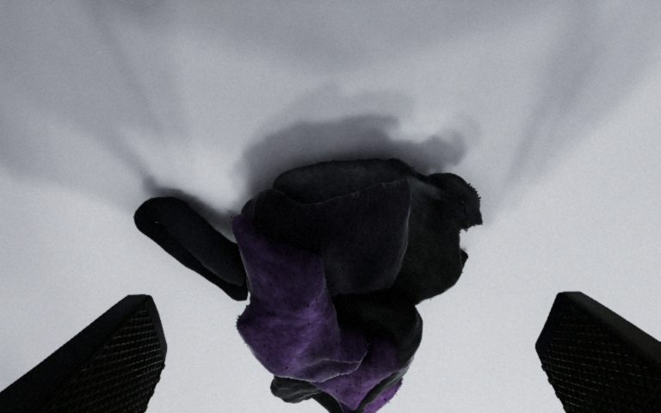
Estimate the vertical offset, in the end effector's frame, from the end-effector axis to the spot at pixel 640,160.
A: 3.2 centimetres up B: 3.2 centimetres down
A: 3.2 centimetres up
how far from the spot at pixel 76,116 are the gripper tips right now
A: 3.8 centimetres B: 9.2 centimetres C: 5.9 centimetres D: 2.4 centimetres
B: 9.2 centimetres
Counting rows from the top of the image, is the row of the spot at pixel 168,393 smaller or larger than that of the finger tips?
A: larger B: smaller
A: larger
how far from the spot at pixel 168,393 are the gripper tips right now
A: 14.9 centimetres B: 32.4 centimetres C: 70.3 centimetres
A: 14.9 centimetres
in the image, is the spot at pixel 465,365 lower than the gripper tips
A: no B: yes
B: yes
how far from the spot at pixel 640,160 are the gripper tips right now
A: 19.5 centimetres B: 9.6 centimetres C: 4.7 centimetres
B: 9.6 centimetres
